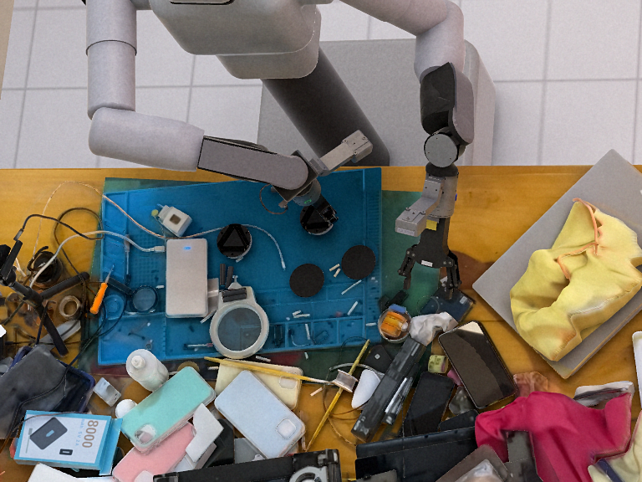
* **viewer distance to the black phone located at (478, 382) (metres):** 4.3
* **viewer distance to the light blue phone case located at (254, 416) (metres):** 4.4
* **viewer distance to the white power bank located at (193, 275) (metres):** 4.5
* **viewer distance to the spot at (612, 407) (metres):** 4.1
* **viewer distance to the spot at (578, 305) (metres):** 4.2
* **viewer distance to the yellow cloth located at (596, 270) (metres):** 4.2
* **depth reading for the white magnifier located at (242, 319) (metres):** 4.5
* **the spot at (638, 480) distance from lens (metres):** 4.1
